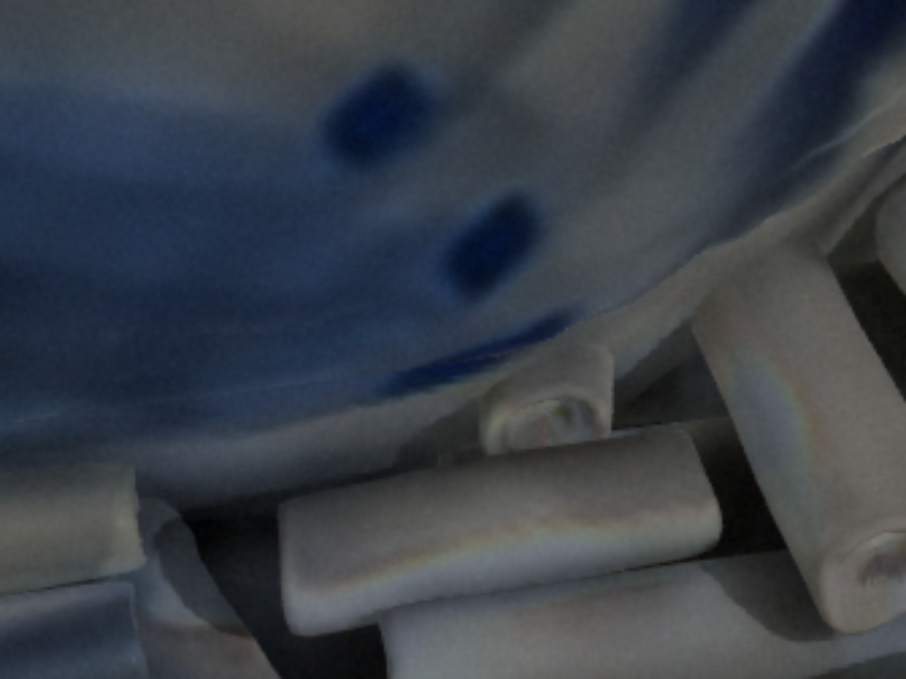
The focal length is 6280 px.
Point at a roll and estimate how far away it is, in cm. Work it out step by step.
Location: (593, 488)
Opposite edges: (281, 571), (708, 480)
Size in pixels = sqrt((708 - 281)^2 + (571 - 480)^2) = 437 px
Physical size: about 5.2 cm
Distance = focal length * physical size / size in pixels = 6280 * 5.2 / 437 = 74.7 cm
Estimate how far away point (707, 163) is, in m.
0.74
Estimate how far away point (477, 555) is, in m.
0.75
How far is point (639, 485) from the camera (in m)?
0.75
